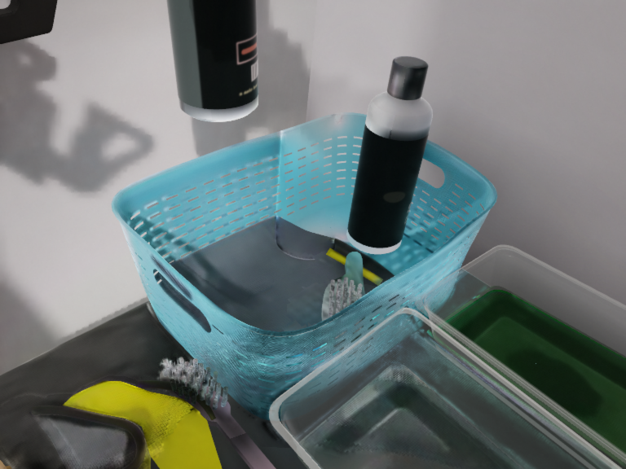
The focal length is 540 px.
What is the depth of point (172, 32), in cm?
31.4
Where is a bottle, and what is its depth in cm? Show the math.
Location: (204, 43)
Edge pixels: (173, 61), (257, 59)
Size in the image = √((257 - 173)² + (61 - 59)²) = 84 px
Actual size ≈ 5.0 cm
Distance = focal length · actual size / size in the image = 540 · 5.0 / 84 = 32.1 cm
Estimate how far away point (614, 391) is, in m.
0.380
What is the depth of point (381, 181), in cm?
43.8
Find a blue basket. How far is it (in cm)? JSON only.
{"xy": [418, 256], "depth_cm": 49.3}
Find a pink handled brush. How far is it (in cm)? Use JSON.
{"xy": [247, 451], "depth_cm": 32.6}
